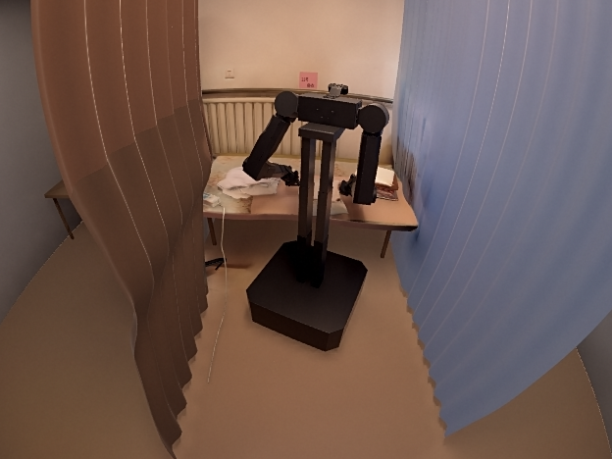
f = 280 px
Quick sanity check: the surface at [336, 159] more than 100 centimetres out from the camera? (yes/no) yes
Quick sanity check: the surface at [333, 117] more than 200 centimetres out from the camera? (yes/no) no
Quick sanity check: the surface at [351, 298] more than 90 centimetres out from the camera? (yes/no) yes
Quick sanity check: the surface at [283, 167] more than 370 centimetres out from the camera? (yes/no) no
